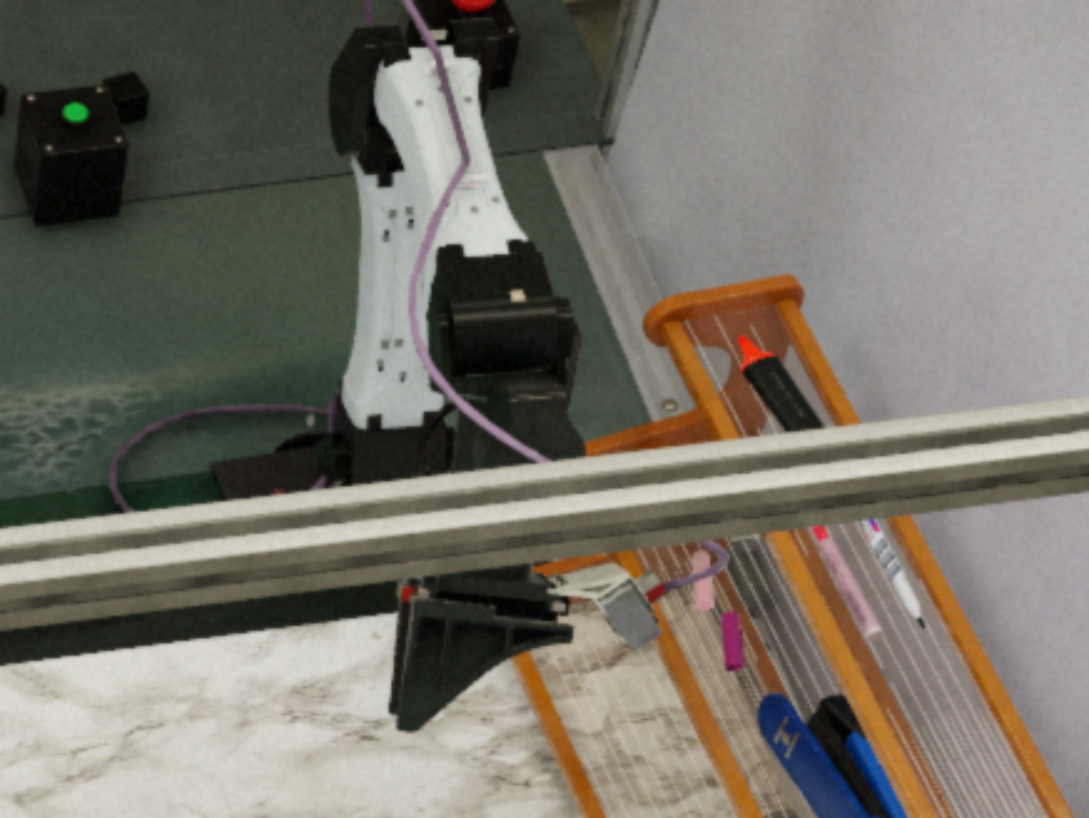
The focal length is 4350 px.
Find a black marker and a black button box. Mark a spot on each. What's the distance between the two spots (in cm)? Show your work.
Black marker: pixel (763, 365), depth ≈ 285.3 cm
Black button box: pixel (68, 173), depth ≈ 326.4 cm
Difference across the image ≈ 49.2 cm
Depth difference = 326.4 − 285.3 = 41.1 cm
Straight-line distance = √(difference across the image² + depth difference²) = √(49.2² + 41.1²) = 64.1 cm
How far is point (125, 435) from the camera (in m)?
3.182
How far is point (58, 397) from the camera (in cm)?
319.9
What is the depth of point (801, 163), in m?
3.073
